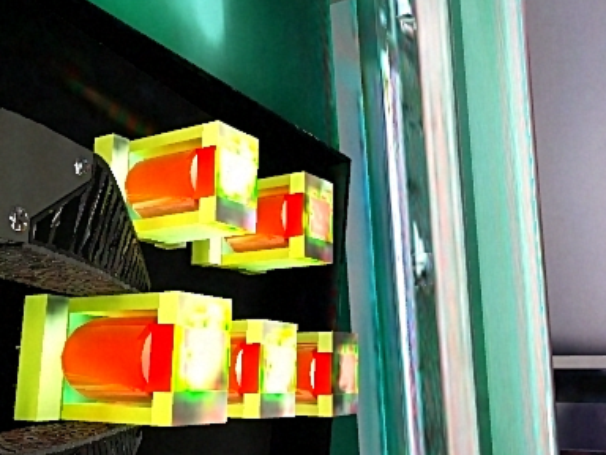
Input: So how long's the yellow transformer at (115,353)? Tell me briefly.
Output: Maybe 2.1 inches.
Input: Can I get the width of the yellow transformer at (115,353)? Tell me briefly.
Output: Best guess: 1.3 inches.
